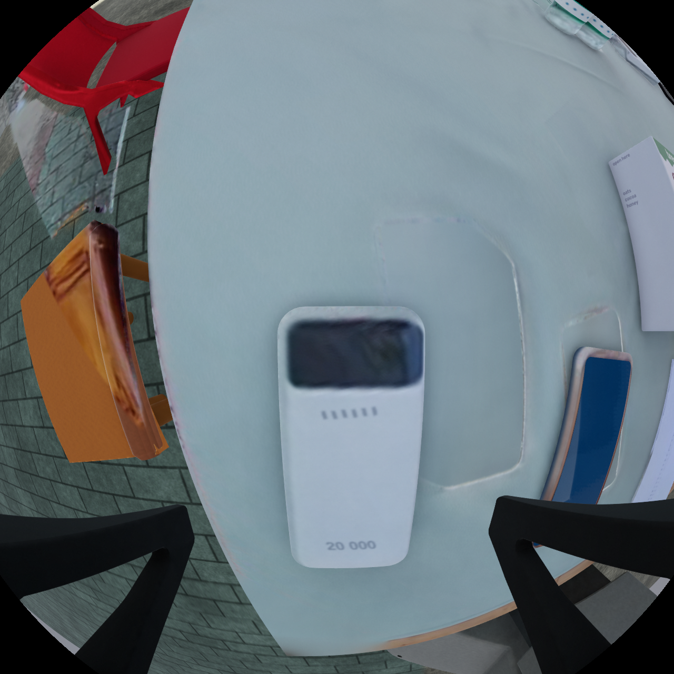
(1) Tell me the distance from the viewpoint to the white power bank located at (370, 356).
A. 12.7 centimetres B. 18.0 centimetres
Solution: A
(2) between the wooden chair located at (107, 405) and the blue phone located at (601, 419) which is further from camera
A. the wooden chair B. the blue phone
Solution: A
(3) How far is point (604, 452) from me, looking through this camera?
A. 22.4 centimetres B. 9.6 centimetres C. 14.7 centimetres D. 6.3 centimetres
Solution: C
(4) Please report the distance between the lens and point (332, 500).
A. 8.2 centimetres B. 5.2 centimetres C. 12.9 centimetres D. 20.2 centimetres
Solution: C
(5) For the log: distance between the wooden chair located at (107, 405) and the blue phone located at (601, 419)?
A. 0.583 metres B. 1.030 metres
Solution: A
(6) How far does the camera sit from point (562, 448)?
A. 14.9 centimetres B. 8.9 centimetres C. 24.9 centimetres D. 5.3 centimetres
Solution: A
